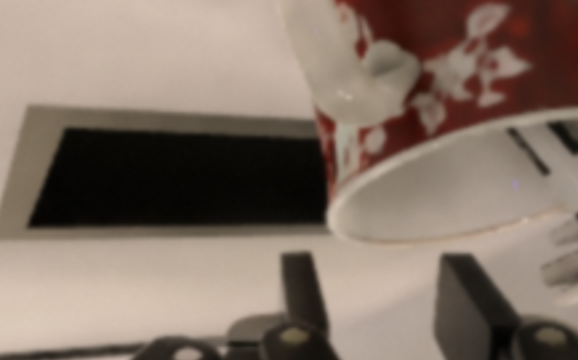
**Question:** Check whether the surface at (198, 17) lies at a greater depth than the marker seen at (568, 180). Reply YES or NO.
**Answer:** YES

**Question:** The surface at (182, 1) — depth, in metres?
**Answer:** Roughly 0.26 m from the viewpoint.

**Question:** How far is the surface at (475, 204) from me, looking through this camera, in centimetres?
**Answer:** 26 cm or so.

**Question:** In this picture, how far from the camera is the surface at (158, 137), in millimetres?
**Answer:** It's 489 mm away.

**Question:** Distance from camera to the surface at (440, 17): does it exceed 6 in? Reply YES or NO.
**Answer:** YES

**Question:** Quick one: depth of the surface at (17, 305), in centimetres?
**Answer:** Maybe 57 cm.

